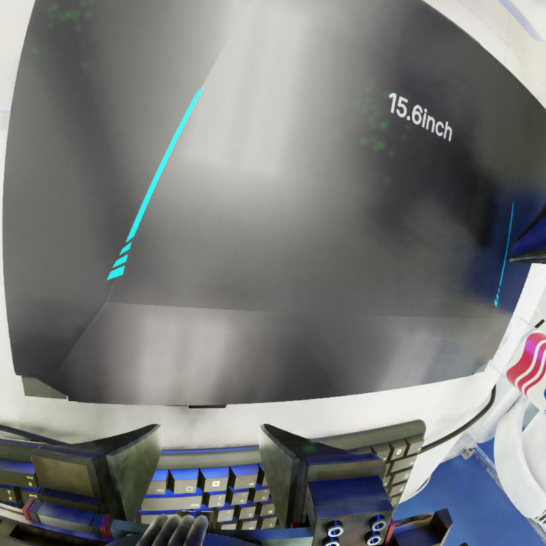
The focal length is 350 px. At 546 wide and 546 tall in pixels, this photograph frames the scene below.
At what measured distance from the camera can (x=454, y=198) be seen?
17.9 cm

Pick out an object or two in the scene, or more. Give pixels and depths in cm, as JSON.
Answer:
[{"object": "black laptop", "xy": [325, 203], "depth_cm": 14.9}]

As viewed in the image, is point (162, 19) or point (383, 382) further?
point (383, 382)

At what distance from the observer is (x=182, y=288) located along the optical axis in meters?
0.139

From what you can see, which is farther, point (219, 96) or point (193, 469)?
point (193, 469)

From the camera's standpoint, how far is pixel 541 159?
20.9 cm

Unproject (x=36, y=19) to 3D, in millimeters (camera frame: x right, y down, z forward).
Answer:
(-83, -95, 82)

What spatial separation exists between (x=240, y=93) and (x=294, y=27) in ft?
0.126

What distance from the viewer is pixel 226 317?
0.496 feet

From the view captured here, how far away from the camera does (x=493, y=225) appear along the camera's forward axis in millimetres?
202

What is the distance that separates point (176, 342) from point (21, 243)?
0.079 meters

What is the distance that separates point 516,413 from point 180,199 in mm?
563

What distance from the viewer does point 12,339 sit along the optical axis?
119 millimetres

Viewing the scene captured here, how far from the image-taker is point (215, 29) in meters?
0.108

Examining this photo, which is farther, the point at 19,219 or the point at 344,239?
the point at 344,239

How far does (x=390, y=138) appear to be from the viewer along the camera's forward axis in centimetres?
15.0

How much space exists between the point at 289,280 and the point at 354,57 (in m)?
0.106

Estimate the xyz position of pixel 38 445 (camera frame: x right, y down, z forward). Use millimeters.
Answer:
(-157, 118, 177)
